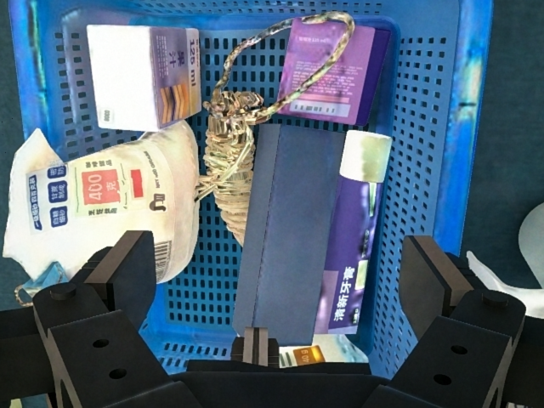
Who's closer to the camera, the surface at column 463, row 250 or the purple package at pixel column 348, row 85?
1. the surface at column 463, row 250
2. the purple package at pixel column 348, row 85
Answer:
2
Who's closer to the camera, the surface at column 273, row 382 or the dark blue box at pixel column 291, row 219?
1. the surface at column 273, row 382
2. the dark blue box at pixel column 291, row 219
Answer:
1
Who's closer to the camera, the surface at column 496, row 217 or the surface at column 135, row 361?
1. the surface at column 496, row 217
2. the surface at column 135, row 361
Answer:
2
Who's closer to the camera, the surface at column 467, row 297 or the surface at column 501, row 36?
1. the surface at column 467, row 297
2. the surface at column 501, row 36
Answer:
1
